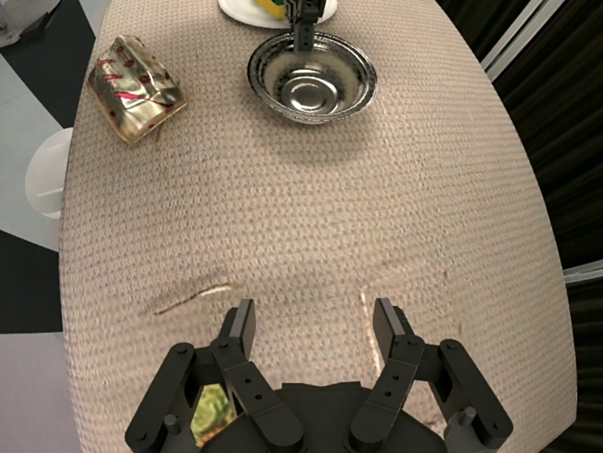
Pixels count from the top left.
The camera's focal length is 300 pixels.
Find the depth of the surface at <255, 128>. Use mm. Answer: 303 mm
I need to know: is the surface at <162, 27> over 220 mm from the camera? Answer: yes
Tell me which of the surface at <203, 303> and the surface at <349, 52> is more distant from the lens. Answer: the surface at <349, 52>
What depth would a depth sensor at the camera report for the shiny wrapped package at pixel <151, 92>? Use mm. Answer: 260 mm
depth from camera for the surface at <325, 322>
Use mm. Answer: 260 mm
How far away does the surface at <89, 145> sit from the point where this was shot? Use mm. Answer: 271 mm
